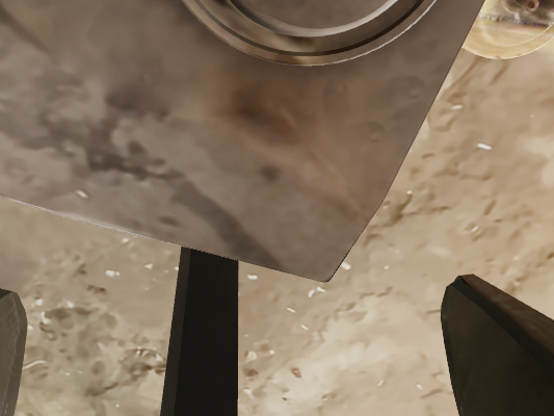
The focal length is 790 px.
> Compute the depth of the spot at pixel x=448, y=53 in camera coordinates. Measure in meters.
0.313 meters.
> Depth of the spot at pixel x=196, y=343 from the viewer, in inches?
21.9 inches.
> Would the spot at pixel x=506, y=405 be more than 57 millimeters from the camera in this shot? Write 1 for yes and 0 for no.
1
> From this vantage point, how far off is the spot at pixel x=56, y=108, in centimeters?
31.7 centimeters.
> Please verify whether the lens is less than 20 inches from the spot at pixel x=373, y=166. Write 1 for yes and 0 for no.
1
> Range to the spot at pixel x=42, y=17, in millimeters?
299 millimeters.
